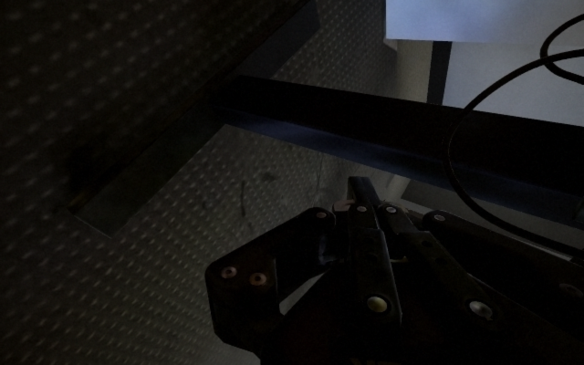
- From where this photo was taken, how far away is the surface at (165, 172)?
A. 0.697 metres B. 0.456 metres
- B.
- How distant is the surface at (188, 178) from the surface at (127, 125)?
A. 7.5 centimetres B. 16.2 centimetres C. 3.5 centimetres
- B.
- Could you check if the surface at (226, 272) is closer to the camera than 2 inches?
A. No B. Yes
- A.
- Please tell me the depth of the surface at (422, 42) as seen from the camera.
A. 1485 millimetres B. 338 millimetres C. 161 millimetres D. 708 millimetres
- A.
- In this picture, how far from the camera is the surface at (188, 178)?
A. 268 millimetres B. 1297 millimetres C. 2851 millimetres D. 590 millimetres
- D.
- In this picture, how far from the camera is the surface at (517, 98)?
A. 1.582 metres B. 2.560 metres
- A.
